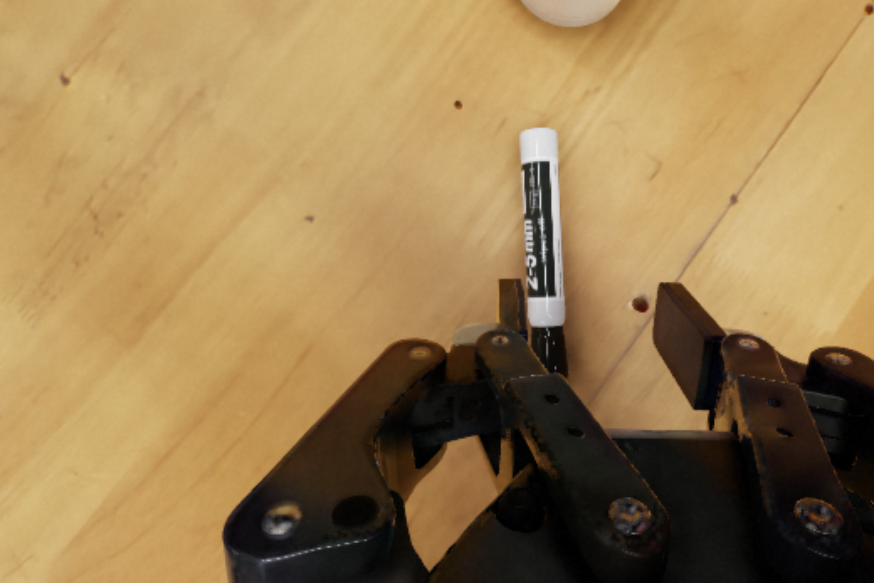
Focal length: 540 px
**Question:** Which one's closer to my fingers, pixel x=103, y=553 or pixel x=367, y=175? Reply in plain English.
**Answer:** In the comparison of pixel x=103, y=553 and pixel x=367, y=175, the gripper's nearest is pixel x=367, y=175.

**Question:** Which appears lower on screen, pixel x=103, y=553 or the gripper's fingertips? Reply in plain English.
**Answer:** In the picture, pixel x=103, y=553 appears lower than the gripper's fingertips.

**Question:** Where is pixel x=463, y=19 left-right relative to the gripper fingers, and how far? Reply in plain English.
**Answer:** The left-right offset of pixel x=463, y=19 with respect to the end effector is 4.4 cm left.

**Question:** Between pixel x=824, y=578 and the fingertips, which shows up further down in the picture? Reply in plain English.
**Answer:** Pixel x=824, y=578 is further down in the picture.

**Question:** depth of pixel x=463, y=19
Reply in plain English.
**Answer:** Looking through the camera, pixel x=463, y=19 is about 27.7 cm away.

